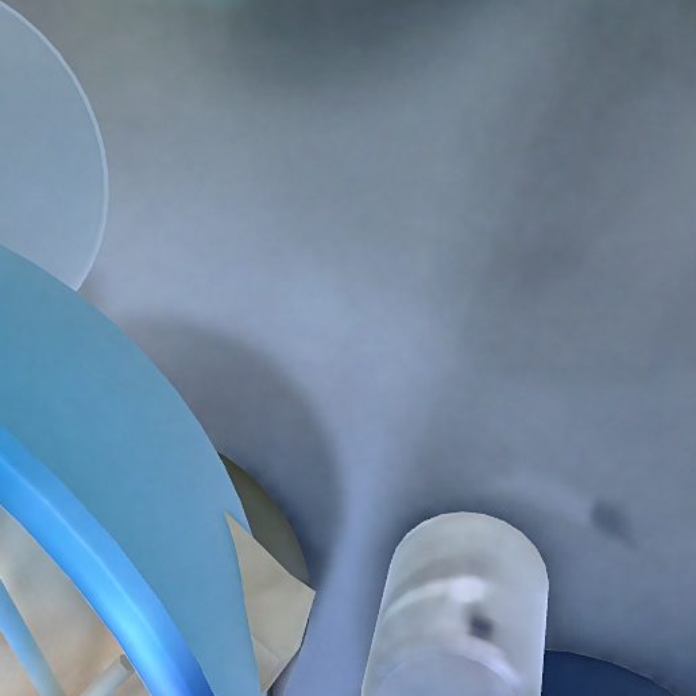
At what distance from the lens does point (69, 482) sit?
106 millimetres

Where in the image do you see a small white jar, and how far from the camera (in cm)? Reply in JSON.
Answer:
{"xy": [471, 615], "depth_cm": 26.7}

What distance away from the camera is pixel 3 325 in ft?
0.40

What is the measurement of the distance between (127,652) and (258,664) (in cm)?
4.0

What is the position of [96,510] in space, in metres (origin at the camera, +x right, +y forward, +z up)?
(-0.022, 0.107, -0.014)

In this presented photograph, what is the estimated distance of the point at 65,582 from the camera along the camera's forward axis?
0.457ft

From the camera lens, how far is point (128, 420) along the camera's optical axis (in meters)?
0.13

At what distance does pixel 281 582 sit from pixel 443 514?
0.17 m

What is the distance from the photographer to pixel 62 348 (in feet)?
0.42

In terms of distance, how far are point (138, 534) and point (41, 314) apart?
3.2cm

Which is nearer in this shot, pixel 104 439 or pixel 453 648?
pixel 104 439

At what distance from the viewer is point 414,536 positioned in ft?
1.01

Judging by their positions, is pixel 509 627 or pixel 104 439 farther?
pixel 509 627

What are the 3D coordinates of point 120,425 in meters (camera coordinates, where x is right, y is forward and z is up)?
(-0.024, 0.126, -0.008)

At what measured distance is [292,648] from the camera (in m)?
0.14

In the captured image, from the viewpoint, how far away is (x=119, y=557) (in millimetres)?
101
